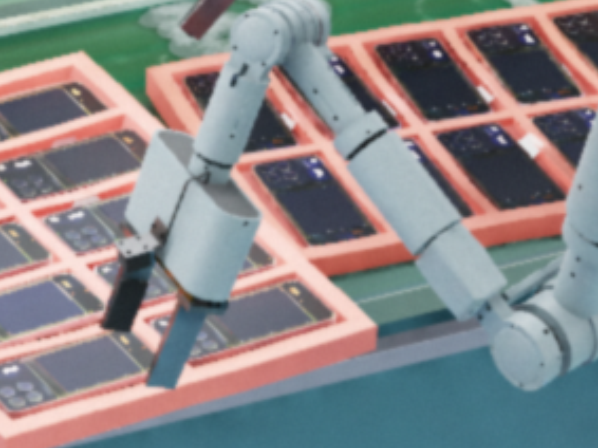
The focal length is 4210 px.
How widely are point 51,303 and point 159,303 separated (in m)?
0.10

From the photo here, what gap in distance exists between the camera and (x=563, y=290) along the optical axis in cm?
353.6

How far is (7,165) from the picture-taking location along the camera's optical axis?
4104 millimetres

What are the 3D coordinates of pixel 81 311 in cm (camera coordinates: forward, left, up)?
(389.1, 20.1, -8.1)

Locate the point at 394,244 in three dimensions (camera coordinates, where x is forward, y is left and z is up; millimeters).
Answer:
(4117, -93, -20)

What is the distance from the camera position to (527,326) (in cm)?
352.7

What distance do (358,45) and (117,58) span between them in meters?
0.26

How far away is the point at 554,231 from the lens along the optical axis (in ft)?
13.75

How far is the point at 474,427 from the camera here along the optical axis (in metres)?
5.24

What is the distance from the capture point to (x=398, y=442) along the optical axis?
17.073 ft

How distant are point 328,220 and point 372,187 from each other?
591 millimetres

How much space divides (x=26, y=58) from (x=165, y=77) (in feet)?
0.56

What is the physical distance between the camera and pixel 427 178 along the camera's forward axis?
11.698ft

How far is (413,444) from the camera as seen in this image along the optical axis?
5202mm

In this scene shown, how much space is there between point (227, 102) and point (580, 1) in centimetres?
104.5

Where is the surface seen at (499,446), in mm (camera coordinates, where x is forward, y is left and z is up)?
(5208, -249, -276)

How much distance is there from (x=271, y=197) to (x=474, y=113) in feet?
0.91

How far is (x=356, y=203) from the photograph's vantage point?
418.2 cm
